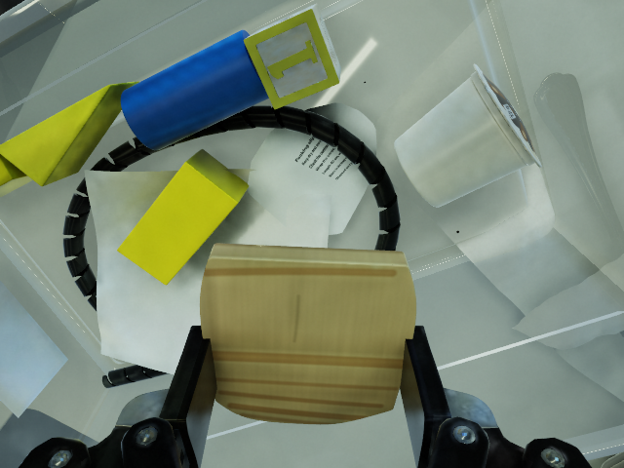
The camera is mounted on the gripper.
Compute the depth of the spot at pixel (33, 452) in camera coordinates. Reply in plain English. It's roughly 10.7 centimeters from the lens.
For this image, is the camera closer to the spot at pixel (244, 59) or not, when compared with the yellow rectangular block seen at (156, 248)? Yes.
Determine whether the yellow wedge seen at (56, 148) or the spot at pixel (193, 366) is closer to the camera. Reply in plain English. The spot at pixel (193, 366) is the nearer one.
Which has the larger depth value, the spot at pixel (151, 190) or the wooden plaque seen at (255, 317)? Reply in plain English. Looks like the spot at pixel (151, 190).
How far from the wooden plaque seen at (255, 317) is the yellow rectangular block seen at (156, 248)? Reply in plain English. Roughly 10.8 centimeters in a straight line.
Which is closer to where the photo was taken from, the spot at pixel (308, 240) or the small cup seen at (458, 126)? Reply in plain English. It's the small cup seen at (458, 126).
